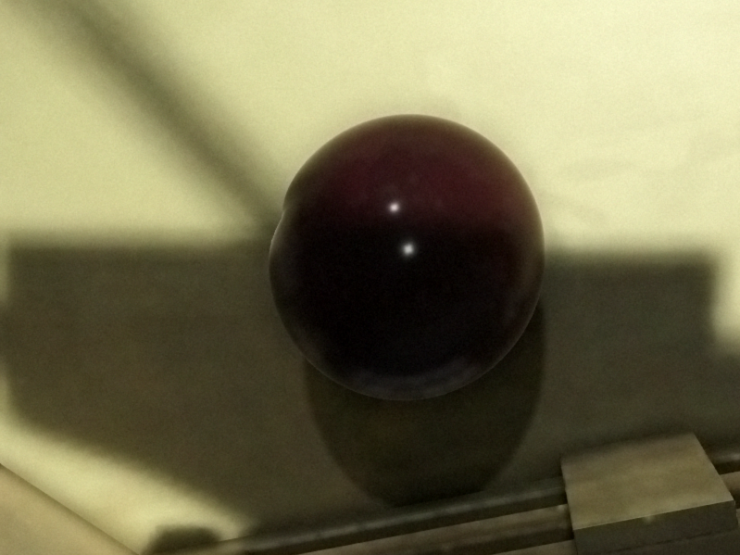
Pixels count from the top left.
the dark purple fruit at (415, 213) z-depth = 19.5 centimetres
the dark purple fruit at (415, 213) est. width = 4.9 centimetres
